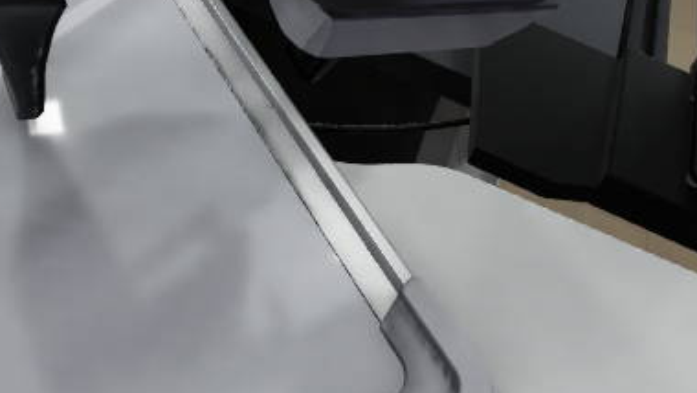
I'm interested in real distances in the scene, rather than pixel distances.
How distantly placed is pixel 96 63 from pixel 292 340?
0.132m

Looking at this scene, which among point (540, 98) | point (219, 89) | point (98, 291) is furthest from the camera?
point (540, 98)

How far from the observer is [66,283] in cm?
18.2

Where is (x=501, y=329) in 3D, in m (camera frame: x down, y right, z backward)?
(0.046, 0.054, -0.212)

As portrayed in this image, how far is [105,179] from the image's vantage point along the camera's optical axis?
0.674 ft

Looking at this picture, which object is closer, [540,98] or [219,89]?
[219,89]

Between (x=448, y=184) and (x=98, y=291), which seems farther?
(x=448, y=184)

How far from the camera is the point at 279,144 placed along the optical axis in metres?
0.226

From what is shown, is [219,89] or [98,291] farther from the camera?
[219,89]

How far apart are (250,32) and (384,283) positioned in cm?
36.8

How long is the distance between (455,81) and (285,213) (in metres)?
0.178

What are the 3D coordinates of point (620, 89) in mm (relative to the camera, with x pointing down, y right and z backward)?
(-58, 147, -312)

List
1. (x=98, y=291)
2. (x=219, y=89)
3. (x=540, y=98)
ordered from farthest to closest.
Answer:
(x=540, y=98) > (x=219, y=89) > (x=98, y=291)

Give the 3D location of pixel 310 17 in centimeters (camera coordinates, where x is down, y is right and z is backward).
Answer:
(-3.5, -0.7, -11.7)

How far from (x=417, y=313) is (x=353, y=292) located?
0.021m

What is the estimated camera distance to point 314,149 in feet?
0.732

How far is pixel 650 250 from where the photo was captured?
1.277 m

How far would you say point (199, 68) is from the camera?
0.244 metres

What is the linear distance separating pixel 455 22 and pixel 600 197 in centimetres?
17.6

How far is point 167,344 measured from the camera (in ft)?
0.578

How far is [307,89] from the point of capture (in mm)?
531

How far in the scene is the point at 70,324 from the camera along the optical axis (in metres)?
0.176

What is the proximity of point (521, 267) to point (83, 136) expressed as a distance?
0.162 meters
